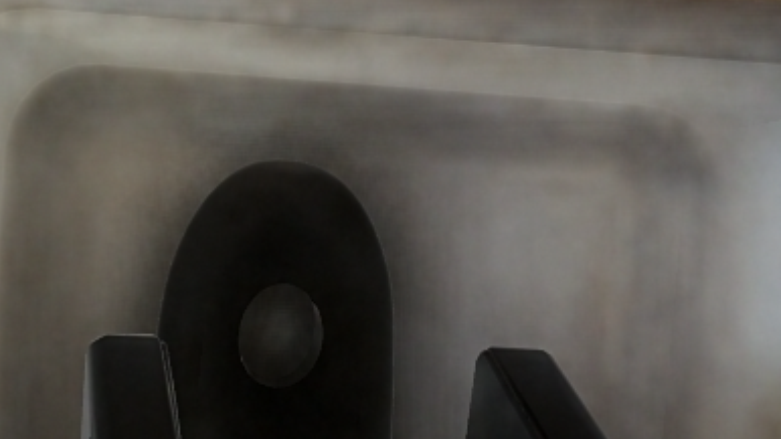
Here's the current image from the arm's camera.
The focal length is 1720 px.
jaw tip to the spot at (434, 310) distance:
39 millimeters.
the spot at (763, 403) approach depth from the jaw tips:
8 millimeters.
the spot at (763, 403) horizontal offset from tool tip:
50 millimeters to the right.
